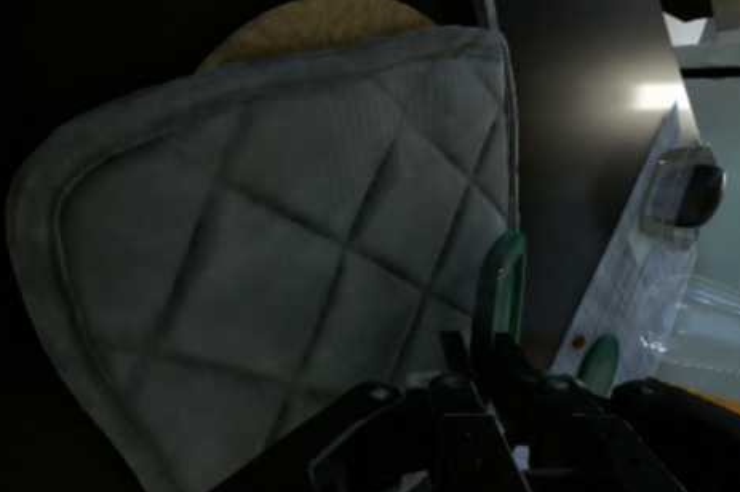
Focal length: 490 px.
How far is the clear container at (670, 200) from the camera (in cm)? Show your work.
Physical size ≈ 8.7 cm
Edges: (662, 245), (692, 140)
Size in the image = √((692 - 662)² + (245 - 140)²) = 109 px
Distance = focal length · physical size / size in the image = 490 · 8.7 / 109 = 39.1 cm
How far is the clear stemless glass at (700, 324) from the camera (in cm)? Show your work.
Physical size ≈ 8.2 cm
Edges: (687, 365), (714, 283)
Size in the image = √((714 - 687)² + (365 - 283)²) = 86 px
Distance = focal length · physical size / size in the image = 490 · 8.2 / 86 = 46.7 cm
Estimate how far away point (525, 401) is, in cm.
13.6
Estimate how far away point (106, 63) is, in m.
0.124
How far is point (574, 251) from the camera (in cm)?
36.3
